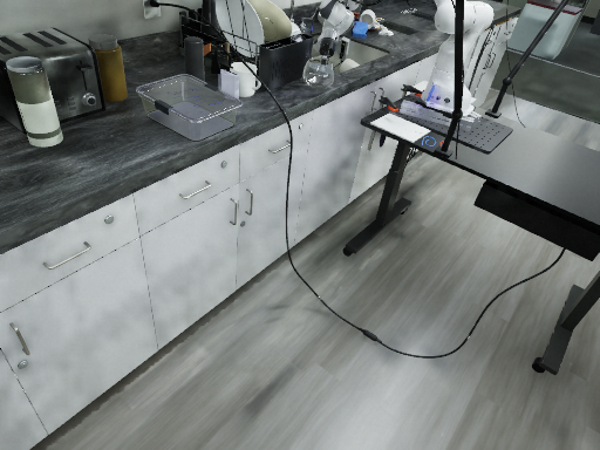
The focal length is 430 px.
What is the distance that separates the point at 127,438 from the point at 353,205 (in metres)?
1.67

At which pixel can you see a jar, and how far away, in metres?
[29,72], 1.018 metres

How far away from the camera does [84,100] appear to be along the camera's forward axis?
49.10 inches

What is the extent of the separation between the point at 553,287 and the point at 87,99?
2263 mm

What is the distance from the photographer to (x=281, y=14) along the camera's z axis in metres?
1.49

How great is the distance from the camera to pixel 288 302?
6.376 feet

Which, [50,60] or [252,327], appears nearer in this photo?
[50,60]

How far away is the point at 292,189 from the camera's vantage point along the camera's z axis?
1.80m

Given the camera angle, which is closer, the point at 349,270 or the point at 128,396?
the point at 128,396

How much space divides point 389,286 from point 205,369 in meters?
0.95

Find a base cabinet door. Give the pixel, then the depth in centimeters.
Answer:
(175,277), 143.8 centimeters

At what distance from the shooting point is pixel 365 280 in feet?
6.91

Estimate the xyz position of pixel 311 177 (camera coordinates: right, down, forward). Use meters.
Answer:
(0.049, -0.207, 1.886)

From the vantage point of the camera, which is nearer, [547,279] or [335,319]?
[335,319]

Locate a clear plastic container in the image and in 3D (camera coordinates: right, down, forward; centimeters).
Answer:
[172, 103], at (-36.7, -35.0, 124.5)

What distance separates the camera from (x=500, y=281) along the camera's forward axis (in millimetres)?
2212

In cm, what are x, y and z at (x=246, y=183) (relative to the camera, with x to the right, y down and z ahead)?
(-18.7, -14.6, 151.4)

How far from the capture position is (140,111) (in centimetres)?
135.2

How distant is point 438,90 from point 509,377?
1213mm

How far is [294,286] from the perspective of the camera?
202.4cm
